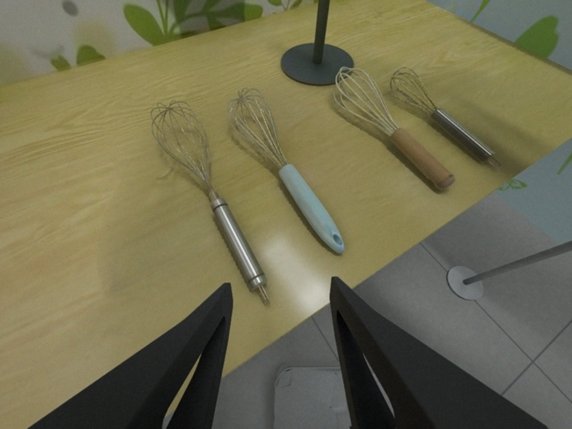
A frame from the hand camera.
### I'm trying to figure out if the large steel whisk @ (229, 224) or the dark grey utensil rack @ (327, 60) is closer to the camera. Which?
Looks like the large steel whisk.

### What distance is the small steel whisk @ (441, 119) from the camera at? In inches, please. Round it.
14 inches.

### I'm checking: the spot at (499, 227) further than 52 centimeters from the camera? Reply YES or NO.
YES

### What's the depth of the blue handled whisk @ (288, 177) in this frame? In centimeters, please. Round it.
Maybe 29 centimeters.

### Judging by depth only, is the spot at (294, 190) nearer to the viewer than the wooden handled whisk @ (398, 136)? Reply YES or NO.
YES

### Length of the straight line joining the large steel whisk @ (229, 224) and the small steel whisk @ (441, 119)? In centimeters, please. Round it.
Roughly 35 centimeters.

